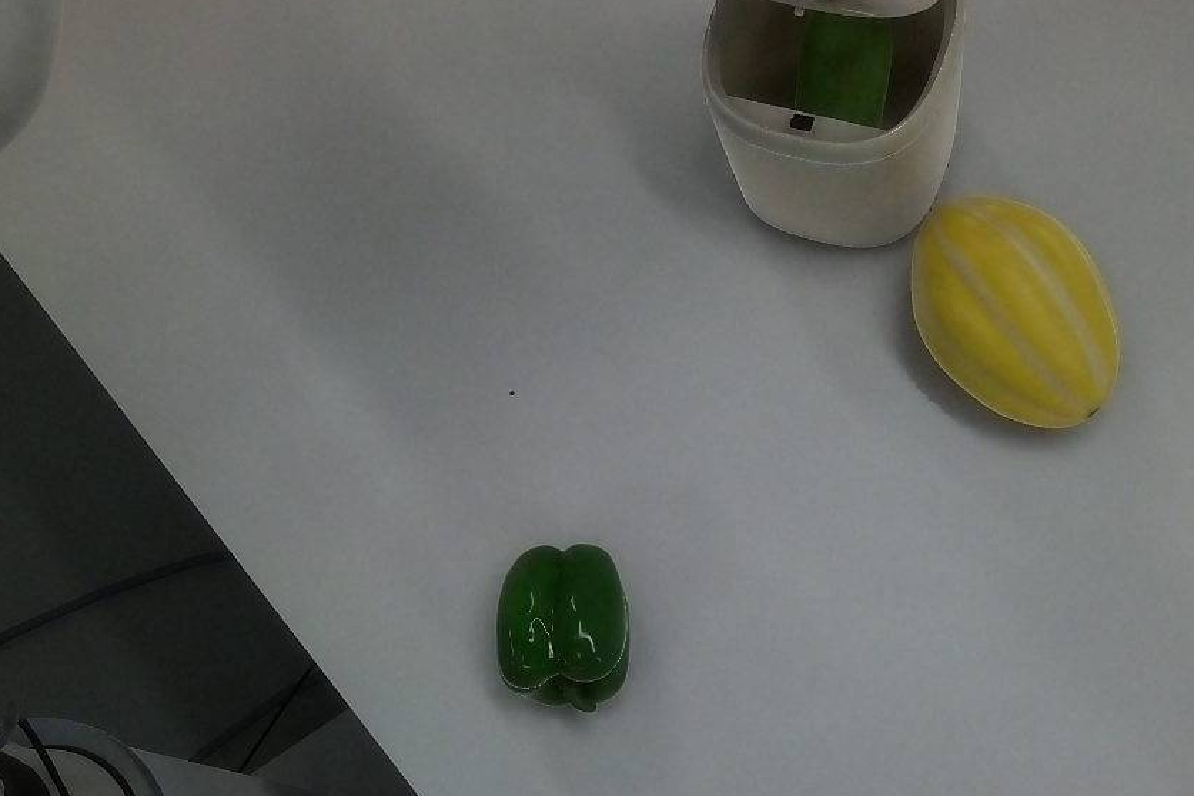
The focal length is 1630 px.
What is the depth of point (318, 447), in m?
1.015
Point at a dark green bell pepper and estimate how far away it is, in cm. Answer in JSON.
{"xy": [565, 601], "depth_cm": 88.6}
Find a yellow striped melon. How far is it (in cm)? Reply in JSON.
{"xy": [1044, 320], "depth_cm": 85.3}
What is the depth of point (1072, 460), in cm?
91.7
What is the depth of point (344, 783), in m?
1.740
